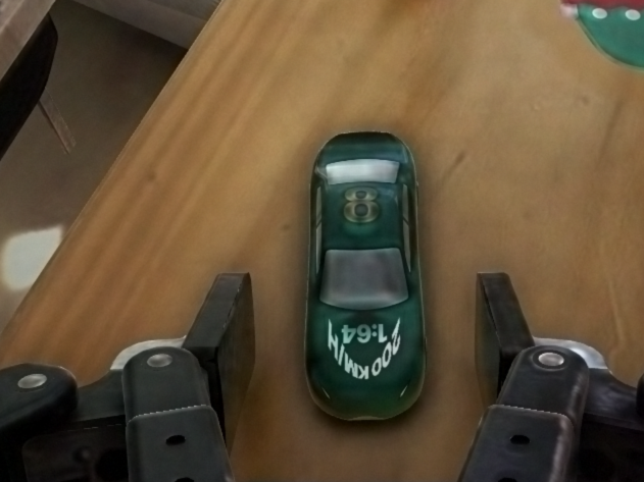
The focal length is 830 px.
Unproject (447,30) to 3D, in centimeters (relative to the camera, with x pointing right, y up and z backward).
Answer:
(3.7, 6.3, -24.4)

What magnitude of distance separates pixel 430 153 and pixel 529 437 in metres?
0.13

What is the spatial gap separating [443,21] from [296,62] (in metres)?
0.05

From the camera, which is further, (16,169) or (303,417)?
(16,169)

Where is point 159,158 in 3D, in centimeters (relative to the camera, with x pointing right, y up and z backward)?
(-4.4, 2.2, -22.7)

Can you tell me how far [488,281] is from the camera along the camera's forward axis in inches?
6.58

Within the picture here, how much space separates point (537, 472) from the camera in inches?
3.85

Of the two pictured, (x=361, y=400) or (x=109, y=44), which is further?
(x=109, y=44)

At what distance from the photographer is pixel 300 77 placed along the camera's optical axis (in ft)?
0.78

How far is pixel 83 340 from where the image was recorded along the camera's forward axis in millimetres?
201

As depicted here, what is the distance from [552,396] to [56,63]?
1.54 metres

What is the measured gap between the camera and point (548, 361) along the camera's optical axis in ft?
0.43

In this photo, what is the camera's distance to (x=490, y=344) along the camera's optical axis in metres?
0.15

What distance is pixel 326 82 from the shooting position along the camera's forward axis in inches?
9.33

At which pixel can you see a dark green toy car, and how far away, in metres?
[367,250], 0.185 metres

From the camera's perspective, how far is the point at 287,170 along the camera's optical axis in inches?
8.74

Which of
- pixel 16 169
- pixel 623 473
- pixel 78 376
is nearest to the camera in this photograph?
pixel 623 473

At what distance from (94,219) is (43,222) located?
120.1 cm
